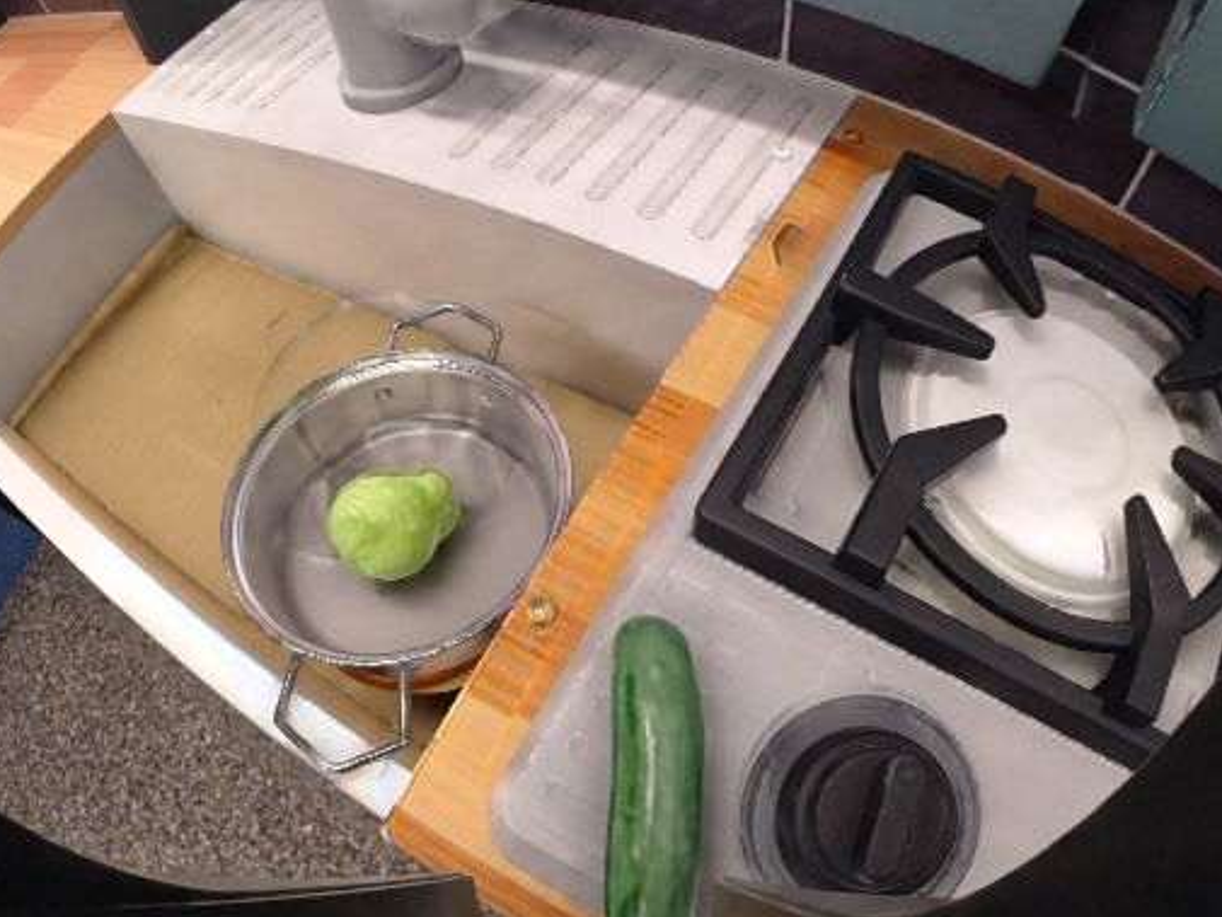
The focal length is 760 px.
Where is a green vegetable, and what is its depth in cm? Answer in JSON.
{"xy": [395, 538], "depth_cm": 18.6}
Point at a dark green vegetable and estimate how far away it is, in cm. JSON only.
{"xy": [664, 731], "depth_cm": 13.0}
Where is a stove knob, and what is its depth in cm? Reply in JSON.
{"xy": [857, 780], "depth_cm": 12.9}
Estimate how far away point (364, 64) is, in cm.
21.6
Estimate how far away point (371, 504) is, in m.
0.184
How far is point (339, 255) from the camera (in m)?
0.290
